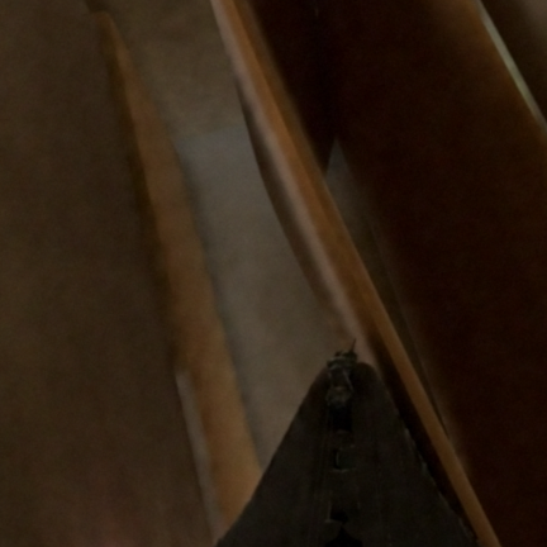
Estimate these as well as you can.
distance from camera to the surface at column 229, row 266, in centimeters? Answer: Roughly 42.4 cm
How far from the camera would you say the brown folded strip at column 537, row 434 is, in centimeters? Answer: Roughly 21.7 cm
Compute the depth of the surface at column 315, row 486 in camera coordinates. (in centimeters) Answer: Roughly 6.7 cm
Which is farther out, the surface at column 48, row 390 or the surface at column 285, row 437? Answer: The surface at column 48, row 390
